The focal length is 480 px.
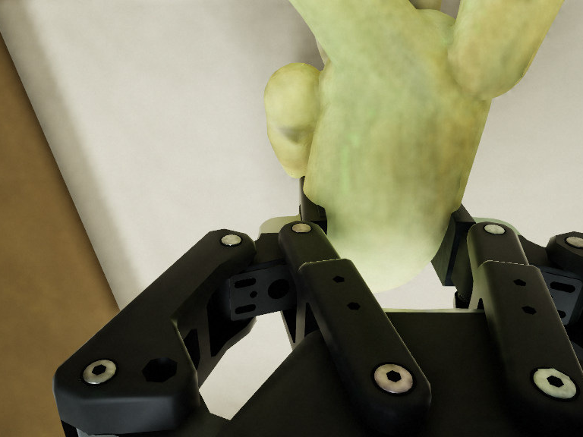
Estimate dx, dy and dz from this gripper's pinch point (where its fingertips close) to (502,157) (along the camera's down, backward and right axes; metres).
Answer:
(-0.020, -0.045, 0.067)

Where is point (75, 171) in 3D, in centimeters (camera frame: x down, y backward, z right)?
(-2.1, -22.1, -10.0)

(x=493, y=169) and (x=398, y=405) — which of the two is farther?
(x=493, y=169)

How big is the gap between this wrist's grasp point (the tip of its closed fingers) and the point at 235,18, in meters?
0.089

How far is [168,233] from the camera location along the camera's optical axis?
23.6 cm

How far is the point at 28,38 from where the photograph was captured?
193 mm

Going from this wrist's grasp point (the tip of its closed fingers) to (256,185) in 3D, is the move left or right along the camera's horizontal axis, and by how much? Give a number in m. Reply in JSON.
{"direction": "left", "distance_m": 0.044}

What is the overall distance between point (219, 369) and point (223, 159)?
0.426 feet

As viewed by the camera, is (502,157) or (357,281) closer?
(357,281)

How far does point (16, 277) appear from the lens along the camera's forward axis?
0.179 m

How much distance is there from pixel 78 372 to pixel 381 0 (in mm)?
95

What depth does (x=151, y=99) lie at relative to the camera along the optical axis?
0.672 feet

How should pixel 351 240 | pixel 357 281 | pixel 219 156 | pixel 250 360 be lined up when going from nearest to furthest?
1. pixel 357 281
2. pixel 351 240
3. pixel 219 156
4. pixel 250 360

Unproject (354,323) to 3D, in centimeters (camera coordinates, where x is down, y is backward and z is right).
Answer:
(1.9, -8.6, 1.1)

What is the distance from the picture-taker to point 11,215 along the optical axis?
0.597 ft

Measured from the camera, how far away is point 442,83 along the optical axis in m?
0.115

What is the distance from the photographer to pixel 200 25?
0.191 meters

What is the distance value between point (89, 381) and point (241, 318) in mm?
50

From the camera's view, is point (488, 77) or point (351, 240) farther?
point (351, 240)

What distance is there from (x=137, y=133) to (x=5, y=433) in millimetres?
125

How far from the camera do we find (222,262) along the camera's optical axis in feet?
0.367

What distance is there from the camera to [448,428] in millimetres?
75

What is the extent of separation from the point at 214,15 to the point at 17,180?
0.333 ft

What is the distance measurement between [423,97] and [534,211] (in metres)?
0.145

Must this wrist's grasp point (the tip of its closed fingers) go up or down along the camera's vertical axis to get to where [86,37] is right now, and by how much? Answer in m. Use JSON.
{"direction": "up", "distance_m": 0.066}

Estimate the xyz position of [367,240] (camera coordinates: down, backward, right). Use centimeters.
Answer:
(0.6, -13.8, 2.1)

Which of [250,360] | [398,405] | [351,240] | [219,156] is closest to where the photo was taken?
[398,405]
